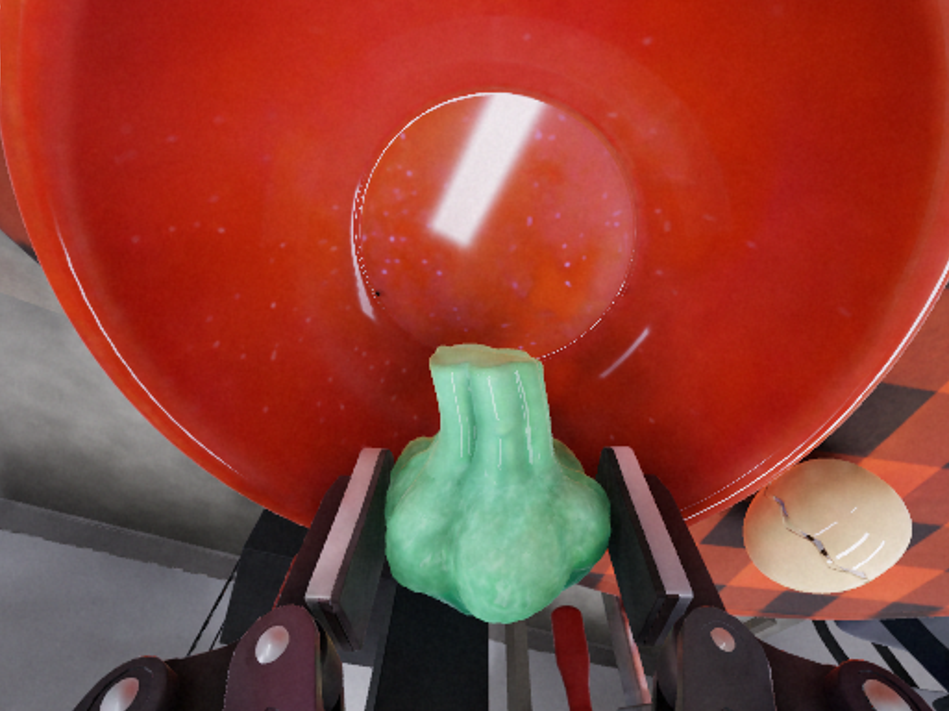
the green broccoli @ (520, 508) est. width: 5.3 cm
the egg @ (787, 569) z distance from camera: 15.6 cm
the green broccoli @ (520, 508) depth (from camera): 7.5 cm
